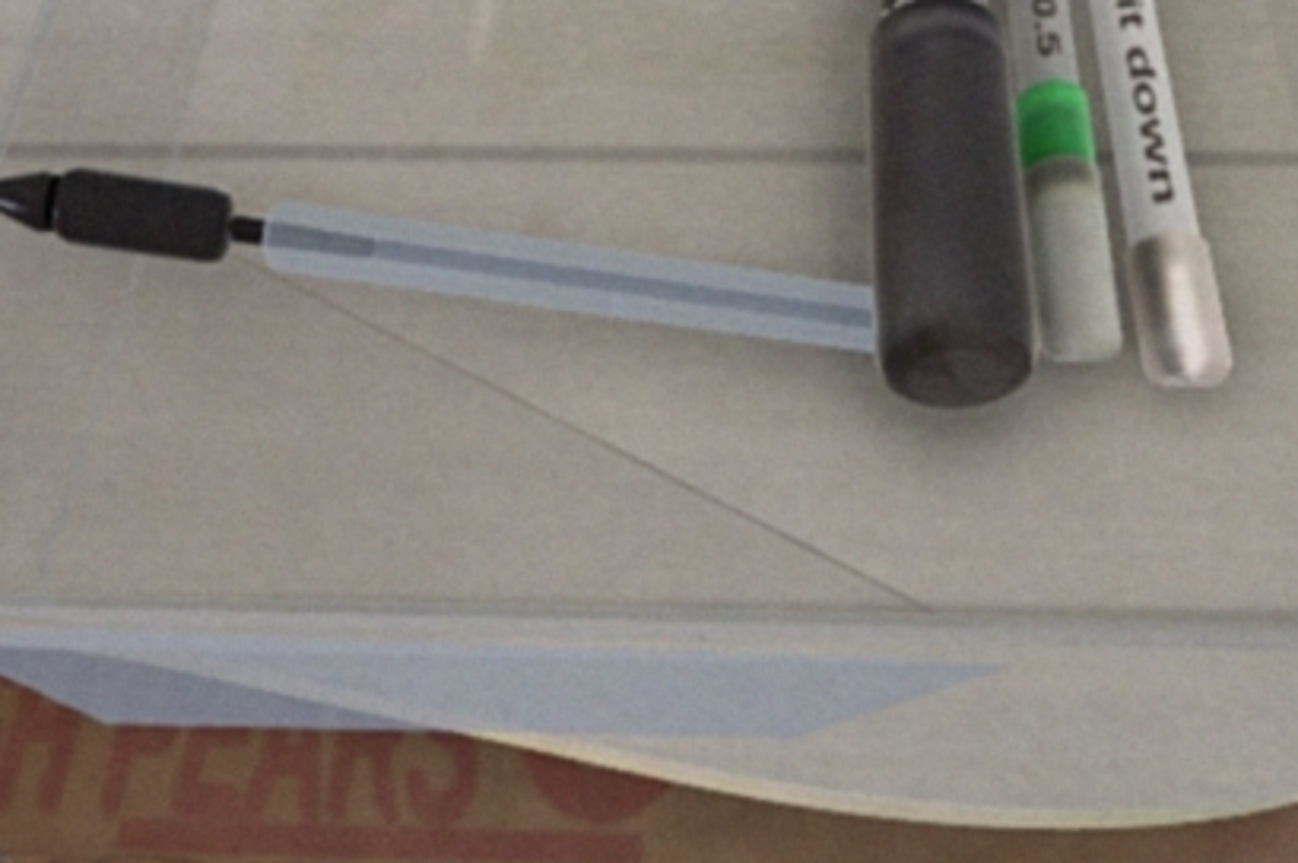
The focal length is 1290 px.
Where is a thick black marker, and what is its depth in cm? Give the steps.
Location: (956, 77)
Opposite edges: (870, 34), (1005, 29)
Size in the image = √((1005 − 870)² + (34 − 29)²) = 135 px
True size ≈ 1.8 cm
Depth = focal length × true size / size in the image = 1290 × 1.8 / 135 = 17.2 cm
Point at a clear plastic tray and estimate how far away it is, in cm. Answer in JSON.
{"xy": [30, 401], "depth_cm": 15.1}
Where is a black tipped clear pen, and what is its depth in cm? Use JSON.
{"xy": [195, 236], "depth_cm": 14.1}
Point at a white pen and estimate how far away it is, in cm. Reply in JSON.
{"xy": [1175, 287], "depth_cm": 16.3}
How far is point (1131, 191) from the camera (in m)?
0.17
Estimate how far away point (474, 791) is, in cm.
17.4
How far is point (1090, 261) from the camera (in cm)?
16.5
